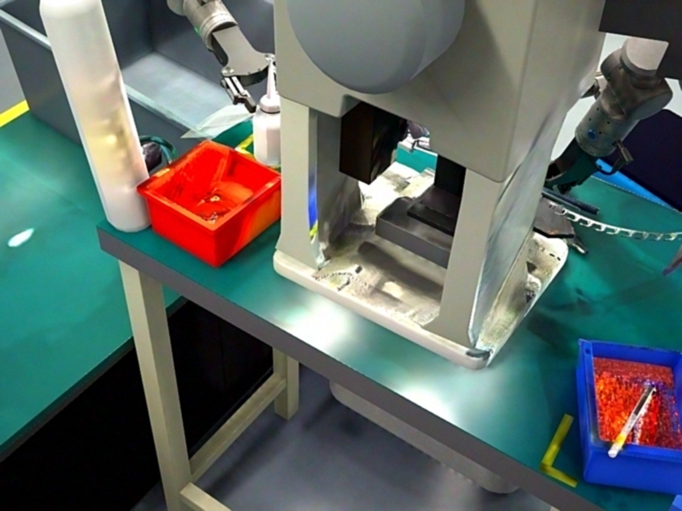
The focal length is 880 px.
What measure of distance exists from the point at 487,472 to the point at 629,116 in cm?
94.0

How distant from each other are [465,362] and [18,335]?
0.750 m

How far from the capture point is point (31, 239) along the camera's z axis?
1.558 meters

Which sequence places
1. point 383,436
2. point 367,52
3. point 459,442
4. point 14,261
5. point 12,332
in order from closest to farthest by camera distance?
point 367,52
point 459,442
point 12,332
point 14,261
point 383,436

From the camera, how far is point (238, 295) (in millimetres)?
1123

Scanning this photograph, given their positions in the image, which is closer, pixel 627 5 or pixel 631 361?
pixel 627 5

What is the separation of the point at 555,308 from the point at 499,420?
0.201 m

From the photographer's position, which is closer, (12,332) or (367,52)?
(367,52)

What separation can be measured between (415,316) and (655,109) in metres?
0.376

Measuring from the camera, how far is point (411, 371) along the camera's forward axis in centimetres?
104.4

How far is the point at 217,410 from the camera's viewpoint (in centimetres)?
182.0

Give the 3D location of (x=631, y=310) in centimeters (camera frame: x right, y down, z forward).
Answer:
(37.4, 7.1, 112.9)

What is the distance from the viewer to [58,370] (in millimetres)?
1350

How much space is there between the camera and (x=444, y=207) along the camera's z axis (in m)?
1.139

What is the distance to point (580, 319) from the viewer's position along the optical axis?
1114 mm

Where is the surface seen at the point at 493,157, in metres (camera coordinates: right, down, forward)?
(0.147, -0.095, 0.850)

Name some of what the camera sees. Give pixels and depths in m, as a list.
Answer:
- crimping press (500, 134): 0.830 m
- white rod (623, 438): 0.873 m
- red parts tray (216, 181): 1.275 m
- blue bin (633, 464): 0.901 m

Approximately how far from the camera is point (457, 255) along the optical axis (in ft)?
3.132
